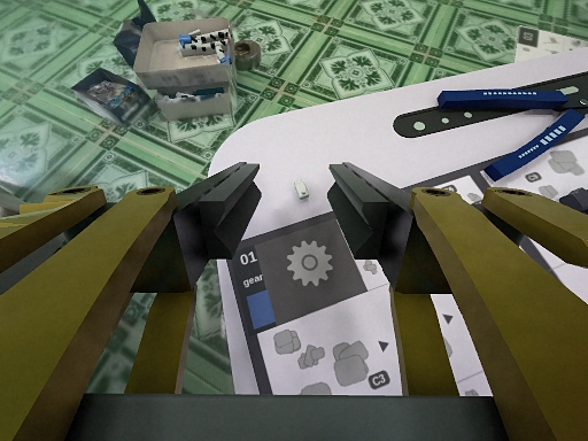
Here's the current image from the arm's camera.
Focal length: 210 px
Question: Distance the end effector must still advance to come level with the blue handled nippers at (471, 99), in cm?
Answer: 6.8 cm

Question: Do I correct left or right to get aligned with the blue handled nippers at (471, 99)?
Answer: Right

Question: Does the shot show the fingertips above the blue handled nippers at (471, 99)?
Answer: No

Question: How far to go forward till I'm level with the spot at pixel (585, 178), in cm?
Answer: 2.7 cm

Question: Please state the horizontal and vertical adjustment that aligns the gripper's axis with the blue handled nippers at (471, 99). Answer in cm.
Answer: Right 14.1 cm and up 4.9 cm

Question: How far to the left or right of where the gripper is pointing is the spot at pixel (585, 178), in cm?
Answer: Right 20.9 cm

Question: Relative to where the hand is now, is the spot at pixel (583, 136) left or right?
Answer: Right

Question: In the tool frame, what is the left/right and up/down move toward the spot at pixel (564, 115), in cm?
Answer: Right 20.7 cm and up 3.7 cm

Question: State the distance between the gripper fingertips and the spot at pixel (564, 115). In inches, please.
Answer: 8.6 in

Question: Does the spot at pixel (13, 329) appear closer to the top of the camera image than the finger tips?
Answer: No

